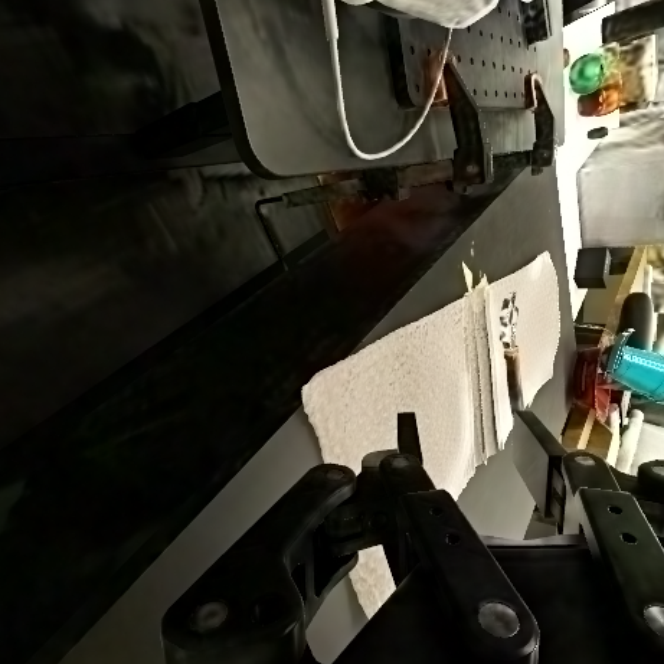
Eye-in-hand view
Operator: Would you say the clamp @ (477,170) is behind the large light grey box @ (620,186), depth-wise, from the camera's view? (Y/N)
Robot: N
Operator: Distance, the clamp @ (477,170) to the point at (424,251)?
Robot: Approx. 125 mm
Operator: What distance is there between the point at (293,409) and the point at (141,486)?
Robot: Approx. 109 mm
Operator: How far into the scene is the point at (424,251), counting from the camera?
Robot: Approx. 454 mm
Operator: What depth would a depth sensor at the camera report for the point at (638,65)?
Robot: Approx. 1085 mm
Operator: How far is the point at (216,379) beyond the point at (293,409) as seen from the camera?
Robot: Approx. 97 mm
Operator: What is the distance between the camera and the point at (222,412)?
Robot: Approx. 331 mm
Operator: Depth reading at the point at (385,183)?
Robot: Approx. 406 mm
